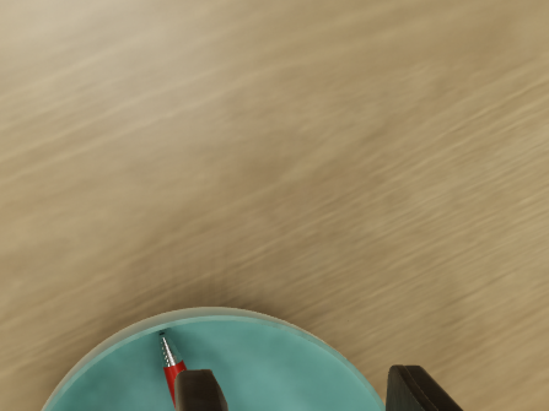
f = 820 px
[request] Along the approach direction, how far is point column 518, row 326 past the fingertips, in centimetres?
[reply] About 25.2 centimetres along the axis.
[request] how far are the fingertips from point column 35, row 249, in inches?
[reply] It's 9.7 inches.
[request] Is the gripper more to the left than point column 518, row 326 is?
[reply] Yes
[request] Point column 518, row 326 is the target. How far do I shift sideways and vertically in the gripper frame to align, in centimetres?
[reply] Go 17.3 centimetres right and 7.5 centimetres down.
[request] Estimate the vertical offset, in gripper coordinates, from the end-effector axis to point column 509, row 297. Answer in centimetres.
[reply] You'd move 5.8 centimetres down.
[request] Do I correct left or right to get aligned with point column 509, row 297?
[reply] Point column 509, row 297? right.
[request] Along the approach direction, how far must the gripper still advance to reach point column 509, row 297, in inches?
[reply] Roughly 9.9 inches ahead of the tips.
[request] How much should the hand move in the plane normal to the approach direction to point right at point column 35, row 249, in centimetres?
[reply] Move 7.9 centimetres left and 2.5 centimetres down.
